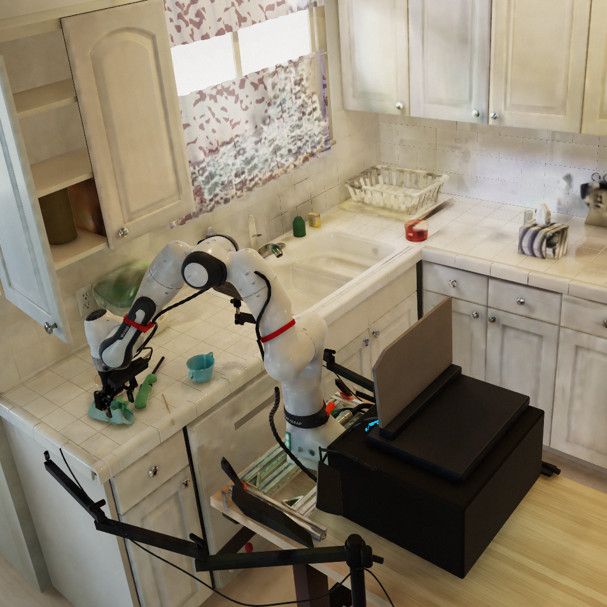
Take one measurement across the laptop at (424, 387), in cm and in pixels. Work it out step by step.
True span ≈ 33.8 cm
Edge pixels: (388, 344), (482, 458)
Apparent span = √((482 - 388)² + (458 - 344)²) = 148 px
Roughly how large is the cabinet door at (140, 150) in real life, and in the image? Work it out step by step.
True span ≈ 72.7 cm
Edge pixels: (110, 7), (157, 228)
Apparent span = √((157 - 110)² + (228 - 7)²) = 226 px
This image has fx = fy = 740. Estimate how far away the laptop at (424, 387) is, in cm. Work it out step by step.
Distance = focal length · true span / apparent span = 740 · 33.8 / 148 = 169.0 cm
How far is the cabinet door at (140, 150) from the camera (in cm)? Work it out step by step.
Distance = focal length · true span / apparent span = 740 · 72.7 / 226 = 238.0 cm
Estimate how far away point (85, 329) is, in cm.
220.7
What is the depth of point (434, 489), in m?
1.690
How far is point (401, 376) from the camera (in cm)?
184.7
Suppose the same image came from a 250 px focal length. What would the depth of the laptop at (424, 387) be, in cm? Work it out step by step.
Distance = focal length · true span / apparent span = 250 · 33.8 / 148 = 57.1 cm
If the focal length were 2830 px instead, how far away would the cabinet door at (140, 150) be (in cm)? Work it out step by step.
Distance = focal length · true span / apparent span = 2830 · 72.7 / 226 = 910.4 cm
